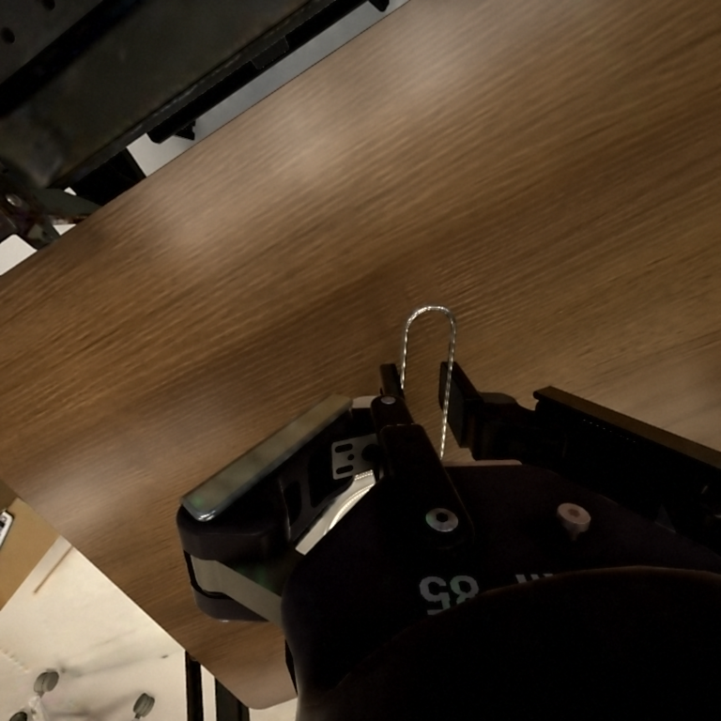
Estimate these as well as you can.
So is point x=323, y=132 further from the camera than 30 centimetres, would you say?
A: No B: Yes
A
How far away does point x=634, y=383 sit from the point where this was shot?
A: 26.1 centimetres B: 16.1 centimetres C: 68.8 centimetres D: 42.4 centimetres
A
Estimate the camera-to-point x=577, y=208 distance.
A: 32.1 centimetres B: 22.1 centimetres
B
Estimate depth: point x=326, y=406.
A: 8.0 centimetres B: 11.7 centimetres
B
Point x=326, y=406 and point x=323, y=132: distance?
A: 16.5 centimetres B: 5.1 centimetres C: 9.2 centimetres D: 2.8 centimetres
A
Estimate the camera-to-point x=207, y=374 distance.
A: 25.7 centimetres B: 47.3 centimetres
A
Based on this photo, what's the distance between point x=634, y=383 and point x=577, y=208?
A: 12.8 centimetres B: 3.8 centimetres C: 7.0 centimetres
A
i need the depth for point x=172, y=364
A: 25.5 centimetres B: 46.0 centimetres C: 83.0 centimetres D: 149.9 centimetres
A
